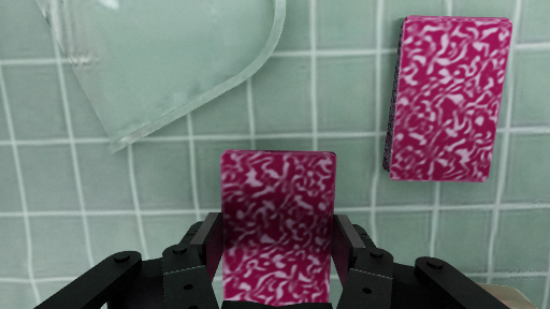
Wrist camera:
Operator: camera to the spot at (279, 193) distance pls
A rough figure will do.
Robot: 0.15 metres.
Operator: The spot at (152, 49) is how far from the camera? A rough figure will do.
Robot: 0.17 metres.
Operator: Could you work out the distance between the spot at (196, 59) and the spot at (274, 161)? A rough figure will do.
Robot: 0.08 metres.
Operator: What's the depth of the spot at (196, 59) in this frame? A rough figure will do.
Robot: 0.17 metres.
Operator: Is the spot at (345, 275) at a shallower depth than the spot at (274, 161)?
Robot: Yes.
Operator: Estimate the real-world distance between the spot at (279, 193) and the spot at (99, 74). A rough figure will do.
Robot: 0.13 metres.
